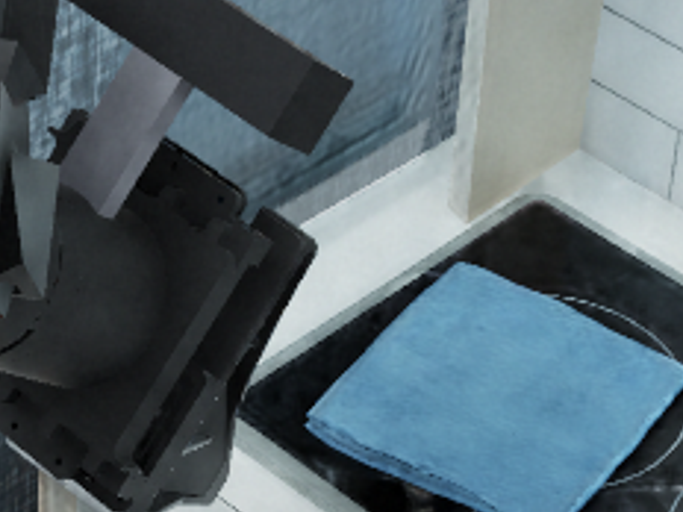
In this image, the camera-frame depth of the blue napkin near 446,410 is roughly 95.9 cm.
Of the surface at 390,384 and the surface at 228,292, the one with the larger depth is the surface at 390,384.
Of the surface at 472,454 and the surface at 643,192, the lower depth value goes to the surface at 472,454.
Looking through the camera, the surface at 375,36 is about 118.0 cm away.
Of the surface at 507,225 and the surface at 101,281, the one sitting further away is the surface at 507,225.
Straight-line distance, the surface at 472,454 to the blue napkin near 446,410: 2.5 cm.
